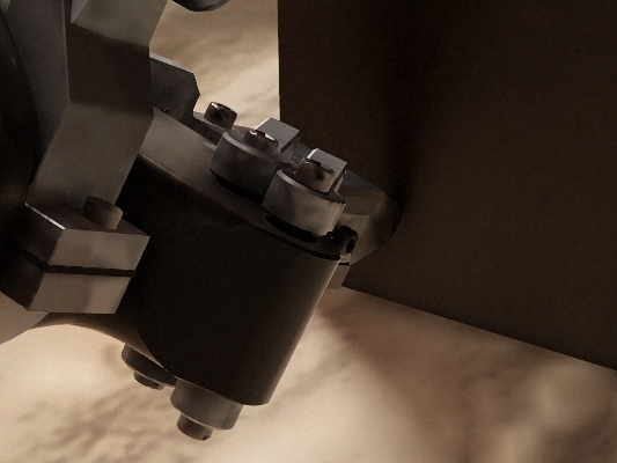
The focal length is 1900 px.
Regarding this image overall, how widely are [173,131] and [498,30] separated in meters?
0.075

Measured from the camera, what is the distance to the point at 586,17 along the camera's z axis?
0.329 metres

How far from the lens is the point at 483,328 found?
39.6 cm

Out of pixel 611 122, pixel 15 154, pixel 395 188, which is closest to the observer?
pixel 15 154

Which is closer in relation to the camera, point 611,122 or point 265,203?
point 265,203

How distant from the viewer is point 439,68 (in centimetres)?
35.1

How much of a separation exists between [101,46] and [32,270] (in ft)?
0.096

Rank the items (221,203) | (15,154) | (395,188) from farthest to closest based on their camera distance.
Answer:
(395,188) → (221,203) → (15,154)

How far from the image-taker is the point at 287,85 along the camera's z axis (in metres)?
0.370

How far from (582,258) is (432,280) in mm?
36

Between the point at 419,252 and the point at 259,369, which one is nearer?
the point at 259,369

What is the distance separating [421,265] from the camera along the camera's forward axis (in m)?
0.390

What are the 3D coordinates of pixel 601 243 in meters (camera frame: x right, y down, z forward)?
(0.056, 0.002, 0.365)

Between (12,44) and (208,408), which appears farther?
(208,408)

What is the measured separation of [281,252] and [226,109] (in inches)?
2.73

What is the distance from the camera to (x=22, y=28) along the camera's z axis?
234mm

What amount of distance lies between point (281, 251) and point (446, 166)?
0.116 m

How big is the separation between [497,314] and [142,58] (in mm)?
162

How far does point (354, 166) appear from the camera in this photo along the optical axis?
0.378 metres

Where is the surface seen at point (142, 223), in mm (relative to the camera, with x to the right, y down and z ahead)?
(-22, -1, 254)

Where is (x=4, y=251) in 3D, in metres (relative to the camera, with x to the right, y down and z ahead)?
(-0.037, 0.002, 0.232)

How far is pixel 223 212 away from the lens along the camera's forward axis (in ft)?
0.844

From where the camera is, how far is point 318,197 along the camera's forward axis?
25.9 cm
